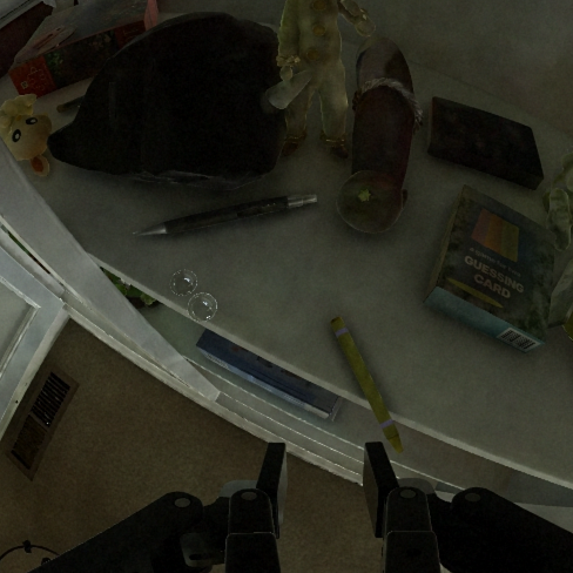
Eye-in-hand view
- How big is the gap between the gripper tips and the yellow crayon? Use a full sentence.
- The gap from the gripper tips to the yellow crayon is around 81 mm.
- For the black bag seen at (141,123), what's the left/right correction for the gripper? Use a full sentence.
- Compared with the fingertips, the black bag sits off to the side by 124 mm to the left.
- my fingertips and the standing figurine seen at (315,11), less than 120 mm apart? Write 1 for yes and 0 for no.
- 0
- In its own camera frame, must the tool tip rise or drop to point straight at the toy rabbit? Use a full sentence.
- From the wrist cam's viewpoint, getting the tool on the toy rabbit means going up.
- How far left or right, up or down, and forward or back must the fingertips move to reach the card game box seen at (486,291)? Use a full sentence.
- From the current fingertip position, the card game box seen at (486,291) is reached by moving 106 mm to the right, 67 mm up and 82 mm forward.
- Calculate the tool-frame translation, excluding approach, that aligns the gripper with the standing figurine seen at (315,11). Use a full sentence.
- To line the gripper up with the standing figurine seen at (315,11) in its own frame, it should move 4 mm to the left and 243 mm up.
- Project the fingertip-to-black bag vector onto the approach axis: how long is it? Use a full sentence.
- Depth-wise, along the approach, the black bag lies in front of the fingers by 83 mm.
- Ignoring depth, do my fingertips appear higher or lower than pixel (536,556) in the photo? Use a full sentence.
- In the photo, the fingertips appear higher than pixel (536,556).
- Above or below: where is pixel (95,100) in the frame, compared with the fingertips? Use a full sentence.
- Pixel (95,100) appears above the fingertips in the frame.
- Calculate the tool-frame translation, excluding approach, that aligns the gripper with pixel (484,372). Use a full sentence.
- To center pixel (484,372) on the tool axis, the gripper moves 109 mm to the right and 13 mm up.
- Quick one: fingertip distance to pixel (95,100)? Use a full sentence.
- From the fingertips, the distance to pixel (95,100) comes to 301 mm.
